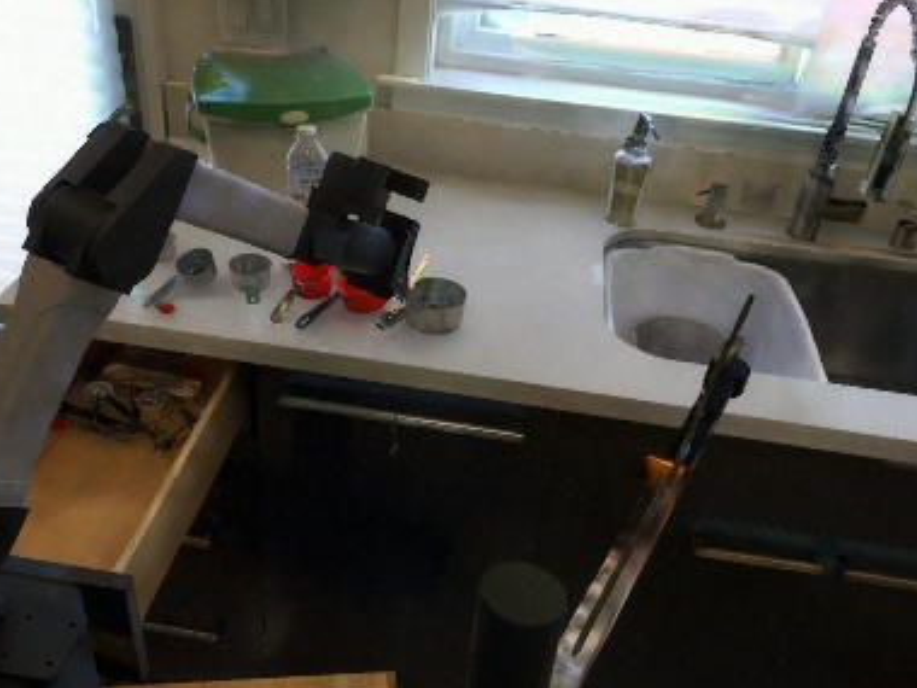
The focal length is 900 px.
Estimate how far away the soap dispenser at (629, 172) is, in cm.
148.4
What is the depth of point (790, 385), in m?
1.195
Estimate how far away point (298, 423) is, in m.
1.275
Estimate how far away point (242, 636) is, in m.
1.567
